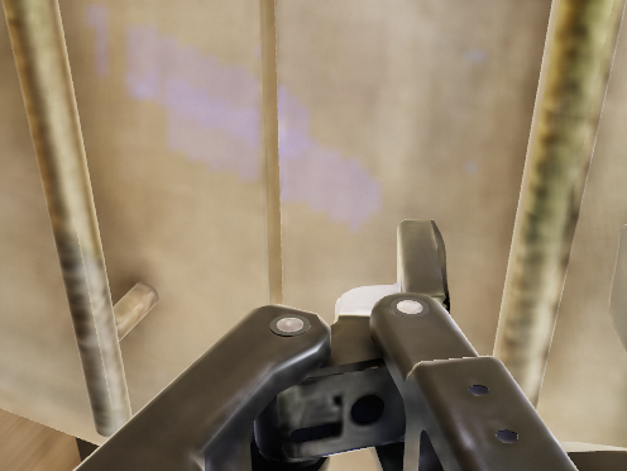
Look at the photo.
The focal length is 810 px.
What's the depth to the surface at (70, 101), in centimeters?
About 19.9 centimeters
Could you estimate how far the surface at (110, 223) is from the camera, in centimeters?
About 25.5 centimeters
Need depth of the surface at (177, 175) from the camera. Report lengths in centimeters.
About 23.2 centimeters
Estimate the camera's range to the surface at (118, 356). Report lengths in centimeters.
About 24.6 centimeters
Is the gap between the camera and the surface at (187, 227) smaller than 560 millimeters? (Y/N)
Y
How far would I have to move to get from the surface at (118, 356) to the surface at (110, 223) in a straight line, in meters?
About 0.041 meters
